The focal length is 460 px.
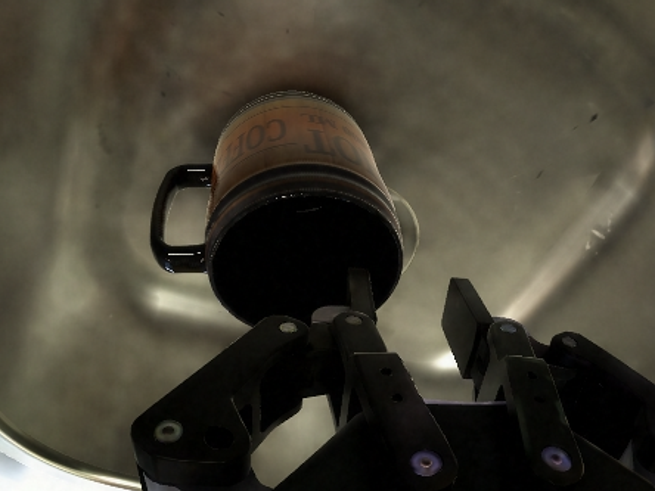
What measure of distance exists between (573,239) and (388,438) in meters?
0.329

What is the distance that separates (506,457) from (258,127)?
18.0cm

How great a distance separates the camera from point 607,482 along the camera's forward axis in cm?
7.1

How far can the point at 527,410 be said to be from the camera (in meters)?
0.085

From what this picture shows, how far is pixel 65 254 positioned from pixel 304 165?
0.630 feet

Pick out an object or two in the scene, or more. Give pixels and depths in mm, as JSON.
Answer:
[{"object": "coffee mug", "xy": [276, 148], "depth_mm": 192}]

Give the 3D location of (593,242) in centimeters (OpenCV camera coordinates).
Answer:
(21.9, -0.2, 33.3)

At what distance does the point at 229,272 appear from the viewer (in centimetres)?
22.9

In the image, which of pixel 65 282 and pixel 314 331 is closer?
pixel 314 331

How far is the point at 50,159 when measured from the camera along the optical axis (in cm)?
20.5

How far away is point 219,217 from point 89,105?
0.374 ft

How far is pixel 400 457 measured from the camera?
0.236 ft

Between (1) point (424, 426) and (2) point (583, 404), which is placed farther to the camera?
(2) point (583, 404)

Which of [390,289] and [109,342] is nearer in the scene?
[390,289]

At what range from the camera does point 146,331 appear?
1.052ft

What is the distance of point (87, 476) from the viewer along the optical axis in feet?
0.748

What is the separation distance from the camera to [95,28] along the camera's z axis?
186 millimetres

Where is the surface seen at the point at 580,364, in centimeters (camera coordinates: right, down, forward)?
(7.1, 3.3, 11.2)
